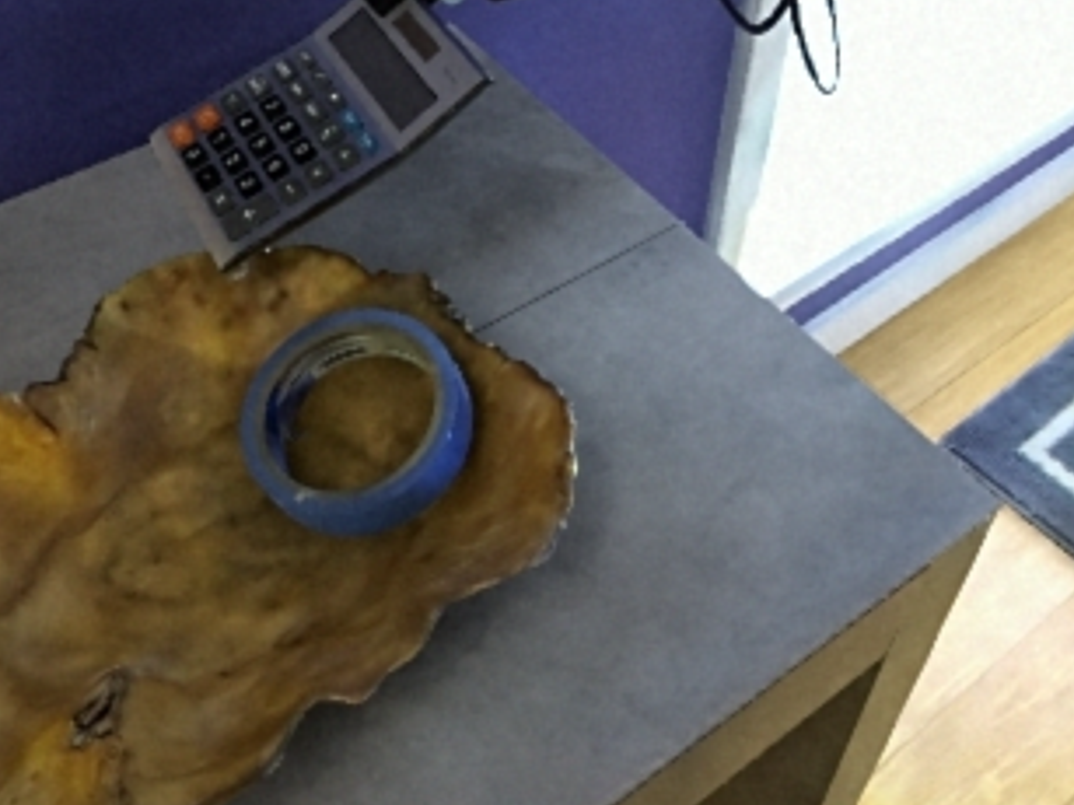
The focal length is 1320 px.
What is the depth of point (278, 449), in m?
0.570
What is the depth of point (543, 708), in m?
0.516
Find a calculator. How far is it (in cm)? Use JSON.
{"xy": [351, 71], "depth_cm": 61.1}
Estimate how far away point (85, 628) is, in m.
0.515
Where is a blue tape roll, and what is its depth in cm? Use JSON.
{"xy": [411, 484], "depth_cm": 53.3}
